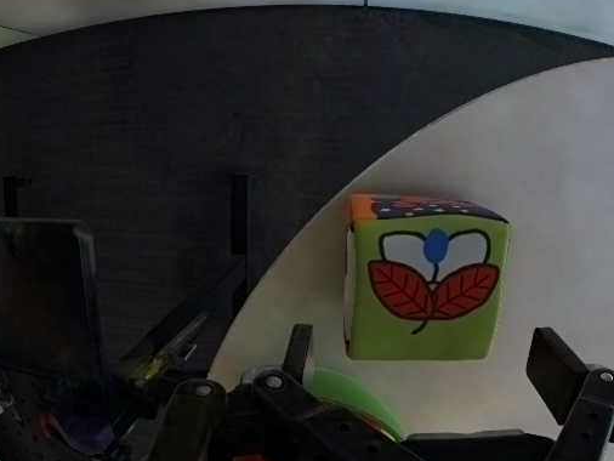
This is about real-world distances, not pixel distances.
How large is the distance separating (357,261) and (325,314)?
4.15 inches

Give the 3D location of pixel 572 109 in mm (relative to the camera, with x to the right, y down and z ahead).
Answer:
(179, -86, 245)

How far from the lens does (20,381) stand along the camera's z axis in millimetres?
352

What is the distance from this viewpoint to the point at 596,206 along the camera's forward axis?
0.255 metres

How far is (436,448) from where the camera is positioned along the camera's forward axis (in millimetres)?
84

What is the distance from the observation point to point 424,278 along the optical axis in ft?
0.646

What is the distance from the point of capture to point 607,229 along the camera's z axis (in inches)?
10.12

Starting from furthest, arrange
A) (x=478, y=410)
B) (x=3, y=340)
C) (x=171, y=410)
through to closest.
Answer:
(x=3, y=340) > (x=478, y=410) > (x=171, y=410)

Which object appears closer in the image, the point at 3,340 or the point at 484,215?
the point at 484,215

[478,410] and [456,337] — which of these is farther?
[478,410]

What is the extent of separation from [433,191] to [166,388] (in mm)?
321

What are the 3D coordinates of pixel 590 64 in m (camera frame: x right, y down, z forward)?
(0.194, -0.120, 0.236)

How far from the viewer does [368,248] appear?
196 mm

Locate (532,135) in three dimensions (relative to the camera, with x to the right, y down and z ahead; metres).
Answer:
(0.148, -0.066, 0.252)

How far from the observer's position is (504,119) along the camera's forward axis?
0.830ft

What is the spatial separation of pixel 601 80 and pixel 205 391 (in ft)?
1.004

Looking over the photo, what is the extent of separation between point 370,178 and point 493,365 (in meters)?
0.167

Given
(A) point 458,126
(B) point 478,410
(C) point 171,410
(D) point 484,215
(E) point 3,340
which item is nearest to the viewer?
(C) point 171,410

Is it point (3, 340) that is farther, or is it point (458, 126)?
point (3, 340)

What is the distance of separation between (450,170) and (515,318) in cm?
11.8

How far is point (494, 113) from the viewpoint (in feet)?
0.830

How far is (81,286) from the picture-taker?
332 mm

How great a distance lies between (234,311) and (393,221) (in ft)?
3.850
